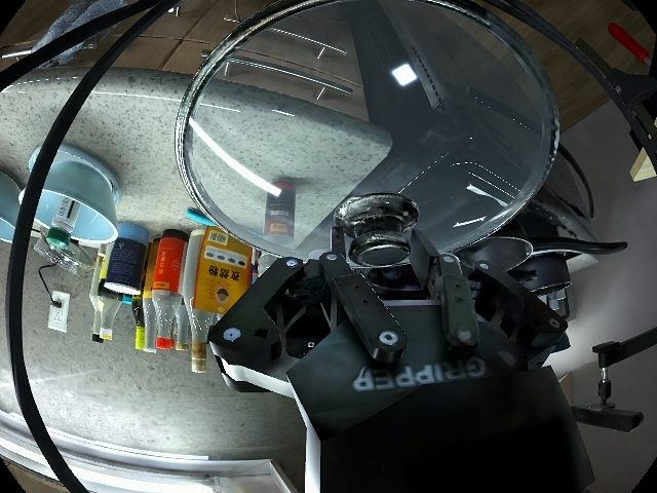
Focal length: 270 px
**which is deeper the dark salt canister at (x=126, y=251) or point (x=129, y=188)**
The dark salt canister at (x=126, y=251) is deeper.

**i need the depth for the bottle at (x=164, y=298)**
Roughly 449 millimetres.

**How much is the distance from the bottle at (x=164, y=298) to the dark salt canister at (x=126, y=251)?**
I get 133 millimetres.

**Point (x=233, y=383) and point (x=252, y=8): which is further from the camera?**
Point (x=252, y=8), I'd say.

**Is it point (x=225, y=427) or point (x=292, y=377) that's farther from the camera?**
Point (x=225, y=427), I'd say.

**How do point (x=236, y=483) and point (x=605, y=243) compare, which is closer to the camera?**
That's point (x=605, y=243).

